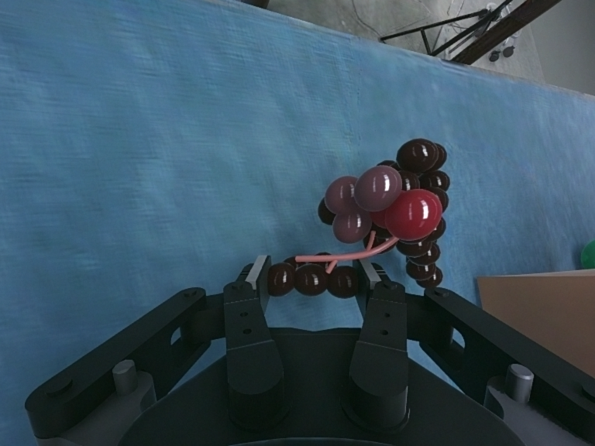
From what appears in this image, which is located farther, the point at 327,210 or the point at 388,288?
the point at 327,210

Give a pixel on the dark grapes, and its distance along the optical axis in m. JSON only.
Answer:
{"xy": [389, 197], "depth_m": 0.105}

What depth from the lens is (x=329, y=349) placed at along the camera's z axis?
76mm

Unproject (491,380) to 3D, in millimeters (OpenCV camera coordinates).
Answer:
(53, 43, 72)

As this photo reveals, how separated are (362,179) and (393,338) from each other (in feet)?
0.202

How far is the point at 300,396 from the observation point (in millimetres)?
61

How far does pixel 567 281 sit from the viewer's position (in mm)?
205

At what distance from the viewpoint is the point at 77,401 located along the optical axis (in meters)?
0.062

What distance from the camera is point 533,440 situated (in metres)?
0.057

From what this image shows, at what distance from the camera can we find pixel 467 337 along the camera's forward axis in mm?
85

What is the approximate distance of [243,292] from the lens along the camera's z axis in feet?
0.356

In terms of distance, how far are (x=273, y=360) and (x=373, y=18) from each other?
1.815 m

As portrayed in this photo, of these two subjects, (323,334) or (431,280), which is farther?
(431,280)

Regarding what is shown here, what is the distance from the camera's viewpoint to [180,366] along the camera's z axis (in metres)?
0.096

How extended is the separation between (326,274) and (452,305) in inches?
2.45

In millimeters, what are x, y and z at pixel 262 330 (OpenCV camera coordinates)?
(-10, 31, 76)

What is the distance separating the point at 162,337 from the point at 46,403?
30 millimetres

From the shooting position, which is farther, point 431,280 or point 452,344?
point 431,280
